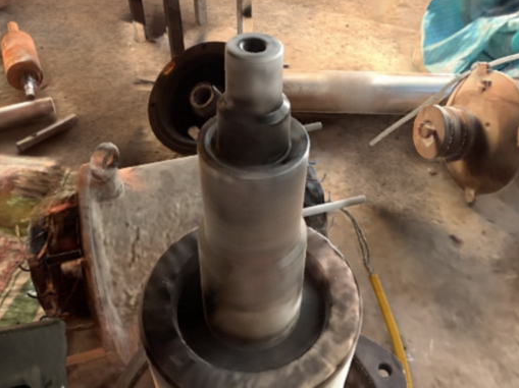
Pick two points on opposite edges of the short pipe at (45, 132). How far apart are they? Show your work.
Actual size ≈ 14.5 cm
Edges: (17, 147), (77, 116)
Apparent size = √((77 - 17)² + (147 - 116)²) = 68 px
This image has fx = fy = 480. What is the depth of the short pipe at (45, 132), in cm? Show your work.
Distance from the camera = focal length · actual size / apparent size = 480 · 14.5 / 68 = 102.4 cm
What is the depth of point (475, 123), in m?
0.911
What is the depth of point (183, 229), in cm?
57.8
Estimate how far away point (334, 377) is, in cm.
20.2
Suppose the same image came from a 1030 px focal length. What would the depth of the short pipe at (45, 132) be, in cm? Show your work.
Distance from the camera = focal length · actual size / apparent size = 1030 · 14.5 / 68 = 219.6 cm
